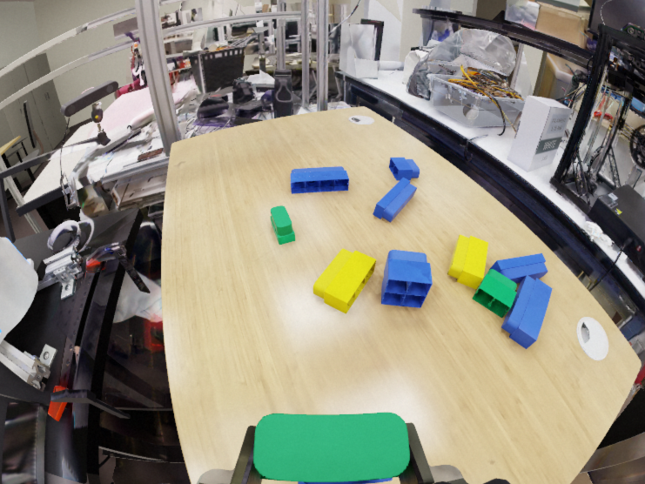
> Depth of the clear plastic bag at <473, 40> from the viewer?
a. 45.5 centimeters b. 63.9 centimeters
b. 63.9 centimeters
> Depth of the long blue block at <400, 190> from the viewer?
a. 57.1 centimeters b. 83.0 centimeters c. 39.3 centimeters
a. 57.1 centimeters
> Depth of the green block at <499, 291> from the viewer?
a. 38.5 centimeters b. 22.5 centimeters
a. 38.5 centimeters
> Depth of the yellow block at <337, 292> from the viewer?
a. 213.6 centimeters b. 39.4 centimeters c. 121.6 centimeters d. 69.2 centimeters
b. 39.4 centimeters
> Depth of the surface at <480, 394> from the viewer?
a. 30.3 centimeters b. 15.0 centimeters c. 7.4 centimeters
a. 30.3 centimeters
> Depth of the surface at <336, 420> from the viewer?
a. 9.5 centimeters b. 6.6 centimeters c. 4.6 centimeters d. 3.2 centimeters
a. 9.5 centimeters
